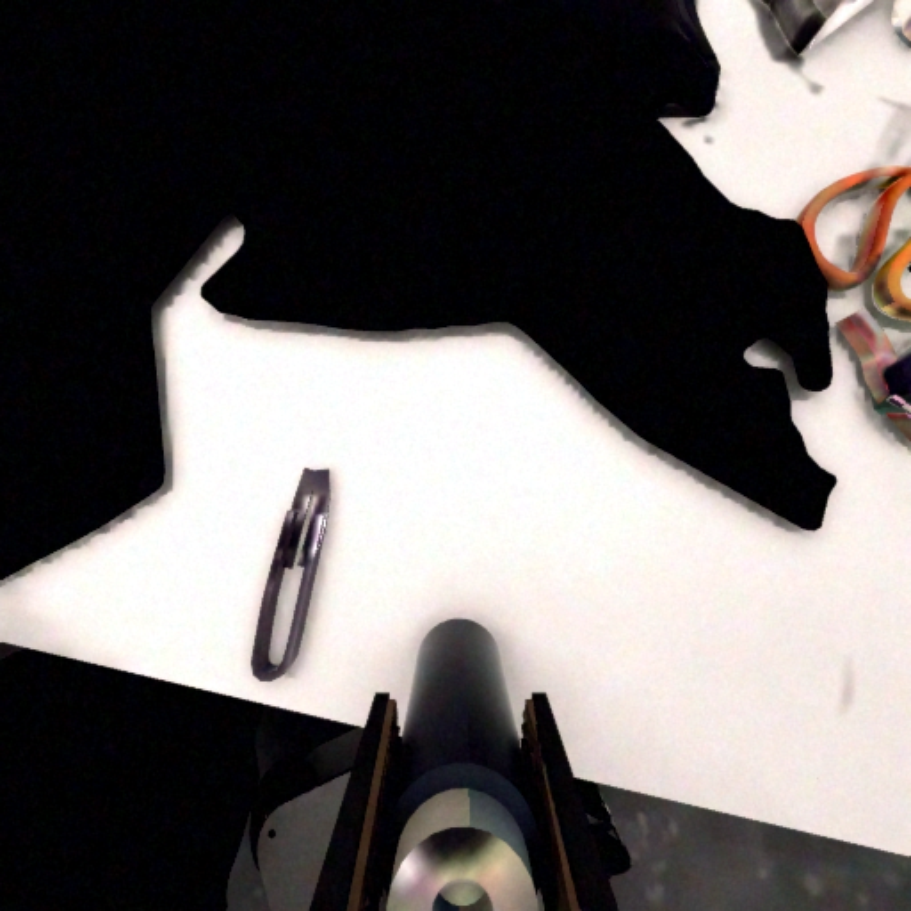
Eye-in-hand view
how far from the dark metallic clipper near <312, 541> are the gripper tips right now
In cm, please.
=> The dark metallic clipper near <312, 541> is 11.7 cm away.
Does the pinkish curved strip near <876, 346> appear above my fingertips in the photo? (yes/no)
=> Yes.
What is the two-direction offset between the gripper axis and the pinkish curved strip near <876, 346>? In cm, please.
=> The in-plane displacement from the gripper axis to the pinkish curved strip near <876, 346> amounts to 24.5 cm to the right and 11.4 cm up.
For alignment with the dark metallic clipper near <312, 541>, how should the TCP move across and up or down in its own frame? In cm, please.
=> The alignment correction needed for the dark metallic clipper near <312, 541> in the tool frame is 7.9 cm to the left and 1.2 cm up.
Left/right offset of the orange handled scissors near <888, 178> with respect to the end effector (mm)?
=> Should be 281 mm to the right.
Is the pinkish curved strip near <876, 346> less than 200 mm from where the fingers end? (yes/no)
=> No.
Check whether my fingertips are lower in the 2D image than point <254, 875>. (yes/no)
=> No.
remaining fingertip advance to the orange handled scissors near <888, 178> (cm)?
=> Still 18.3 cm.
